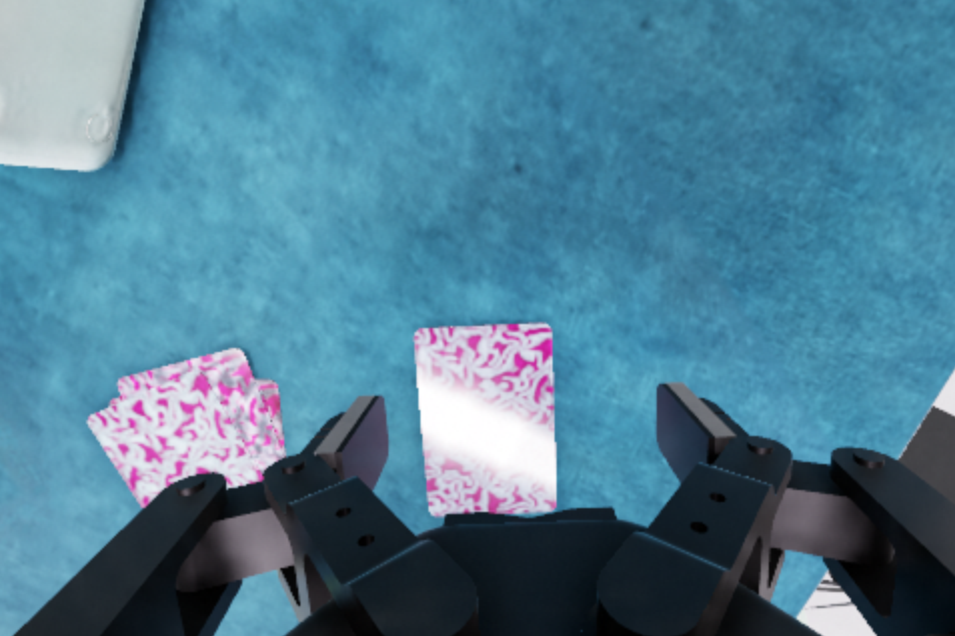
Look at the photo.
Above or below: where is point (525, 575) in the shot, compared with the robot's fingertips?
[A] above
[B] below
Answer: B
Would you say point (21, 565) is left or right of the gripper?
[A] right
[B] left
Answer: B
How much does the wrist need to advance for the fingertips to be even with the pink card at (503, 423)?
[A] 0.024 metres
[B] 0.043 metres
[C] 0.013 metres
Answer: B
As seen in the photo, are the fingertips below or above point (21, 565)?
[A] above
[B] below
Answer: A
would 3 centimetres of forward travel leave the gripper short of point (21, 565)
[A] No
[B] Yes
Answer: B
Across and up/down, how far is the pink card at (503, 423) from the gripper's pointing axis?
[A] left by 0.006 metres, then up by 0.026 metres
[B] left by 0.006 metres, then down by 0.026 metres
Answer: B
